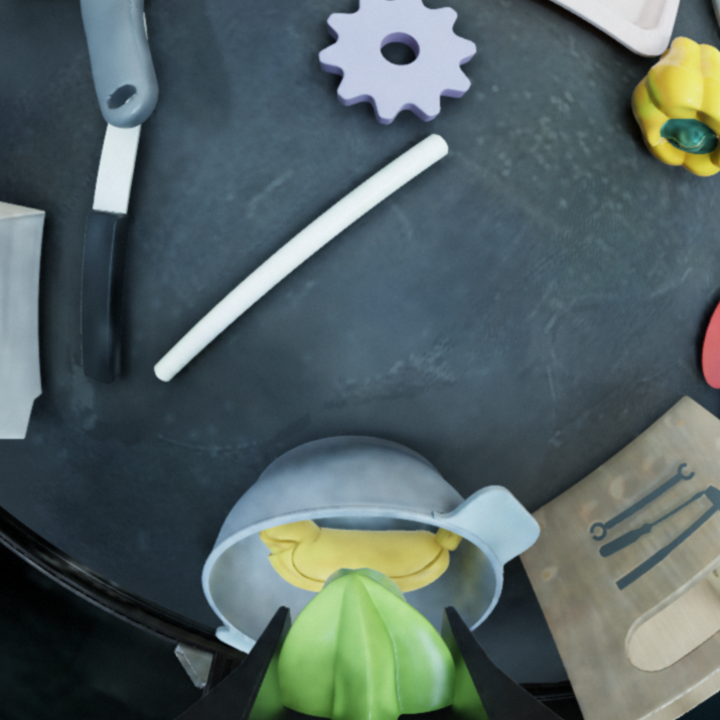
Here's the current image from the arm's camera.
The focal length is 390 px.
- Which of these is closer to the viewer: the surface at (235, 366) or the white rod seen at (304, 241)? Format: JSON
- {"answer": "white rod seen at (304, 241)"}
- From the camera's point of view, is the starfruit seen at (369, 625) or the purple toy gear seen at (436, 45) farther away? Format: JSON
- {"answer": "purple toy gear"}
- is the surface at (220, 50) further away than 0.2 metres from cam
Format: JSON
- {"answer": false}
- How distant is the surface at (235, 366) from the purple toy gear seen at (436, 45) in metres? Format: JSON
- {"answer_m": 0.142}
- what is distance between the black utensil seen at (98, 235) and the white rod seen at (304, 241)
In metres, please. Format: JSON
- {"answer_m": 0.080}
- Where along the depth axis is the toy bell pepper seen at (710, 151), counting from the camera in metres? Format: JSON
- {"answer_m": 0.090}
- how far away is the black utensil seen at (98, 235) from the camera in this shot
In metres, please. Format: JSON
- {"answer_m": 0.118}
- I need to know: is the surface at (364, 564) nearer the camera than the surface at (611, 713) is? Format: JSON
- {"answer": false}
